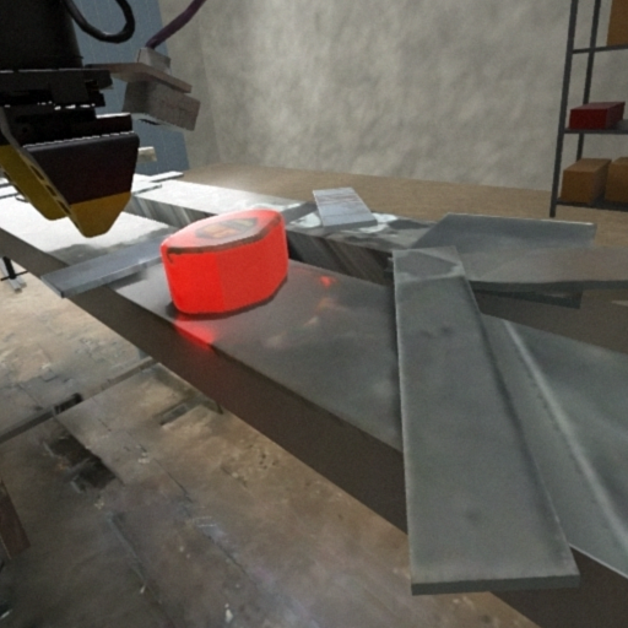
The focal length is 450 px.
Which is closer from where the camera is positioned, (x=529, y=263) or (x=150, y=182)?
(x=529, y=263)

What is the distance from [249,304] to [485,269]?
5.01 inches

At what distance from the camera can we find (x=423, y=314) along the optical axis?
0.647 feet

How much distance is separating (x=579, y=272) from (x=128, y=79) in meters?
0.318

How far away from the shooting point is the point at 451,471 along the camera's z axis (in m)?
0.134

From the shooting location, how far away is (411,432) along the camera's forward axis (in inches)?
5.81

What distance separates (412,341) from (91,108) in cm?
21.4

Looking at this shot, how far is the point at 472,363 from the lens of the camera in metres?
0.168

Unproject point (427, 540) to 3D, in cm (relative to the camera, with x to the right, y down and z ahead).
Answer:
(2.9, 5.5, 12.0)

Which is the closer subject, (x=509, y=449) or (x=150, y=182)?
(x=509, y=449)

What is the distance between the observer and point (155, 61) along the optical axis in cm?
31.7

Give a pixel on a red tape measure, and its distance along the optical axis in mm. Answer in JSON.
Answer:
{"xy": [236, 254], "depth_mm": 227}

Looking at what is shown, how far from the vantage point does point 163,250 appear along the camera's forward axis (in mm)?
232

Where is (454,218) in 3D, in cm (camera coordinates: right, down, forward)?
(10.7, -7.3, 32.9)

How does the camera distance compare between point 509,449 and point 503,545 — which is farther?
point 509,449

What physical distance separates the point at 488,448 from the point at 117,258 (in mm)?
276

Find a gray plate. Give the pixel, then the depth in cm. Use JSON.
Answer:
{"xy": [114, 269], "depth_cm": 30.1}

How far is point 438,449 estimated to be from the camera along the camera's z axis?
141 millimetres

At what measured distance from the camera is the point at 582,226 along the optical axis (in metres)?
0.292
